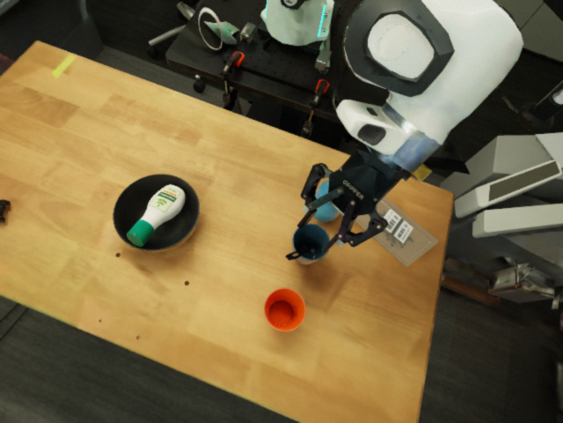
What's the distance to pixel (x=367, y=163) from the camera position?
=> 0.397m.
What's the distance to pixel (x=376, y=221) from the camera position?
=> 0.433m.
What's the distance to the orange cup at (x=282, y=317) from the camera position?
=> 0.638m.
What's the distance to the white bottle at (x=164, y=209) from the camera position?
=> 0.635m.
